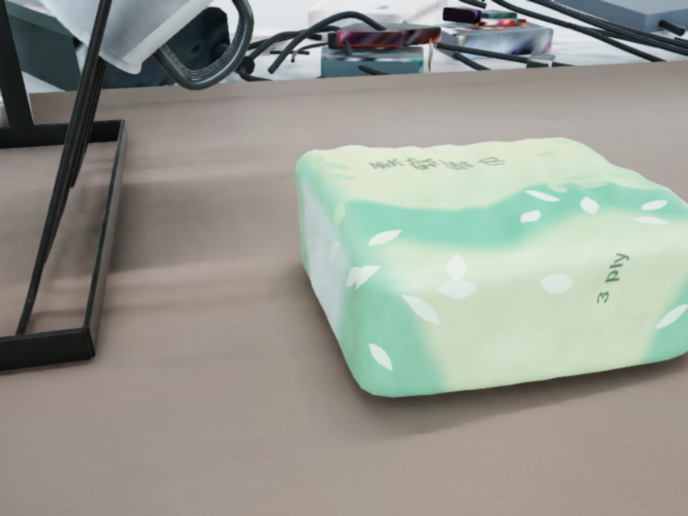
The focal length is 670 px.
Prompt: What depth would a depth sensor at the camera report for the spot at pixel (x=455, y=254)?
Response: Roughly 20.1 cm.

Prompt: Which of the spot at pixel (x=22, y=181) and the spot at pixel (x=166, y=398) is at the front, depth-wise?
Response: The spot at pixel (x=166, y=398).

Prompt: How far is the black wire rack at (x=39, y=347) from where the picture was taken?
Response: Roughly 23.9 cm.

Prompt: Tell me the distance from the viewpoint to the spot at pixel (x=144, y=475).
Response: Roughly 20.2 cm.

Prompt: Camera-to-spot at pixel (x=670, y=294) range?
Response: Roughly 22.8 cm.

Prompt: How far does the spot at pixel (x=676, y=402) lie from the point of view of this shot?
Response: Roughly 23.0 cm.

